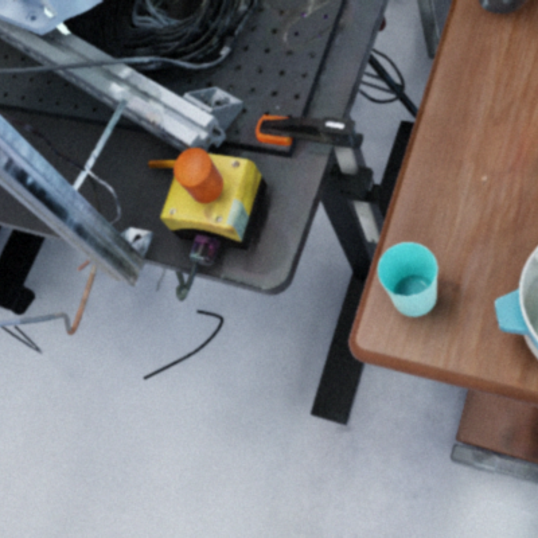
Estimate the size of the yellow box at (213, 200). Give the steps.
Physical span ≈ 10.4 cm
Edges: (197, 261), (226, 156)
Apparent span = √((226 − 197)² + (261 − 156)²) = 109 px
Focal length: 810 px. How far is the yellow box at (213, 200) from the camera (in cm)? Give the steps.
Distance from the camera = focal length × physical span / apparent span = 810 × 10.4 / 109 = 77.3 cm
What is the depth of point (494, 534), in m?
1.326
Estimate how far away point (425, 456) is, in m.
1.399
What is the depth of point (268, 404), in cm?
150.6
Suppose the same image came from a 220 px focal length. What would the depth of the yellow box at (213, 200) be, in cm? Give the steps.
Distance from the camera = focal length × physical span / apparent span = 220 × 10.4 / 109 = 21.0 cm
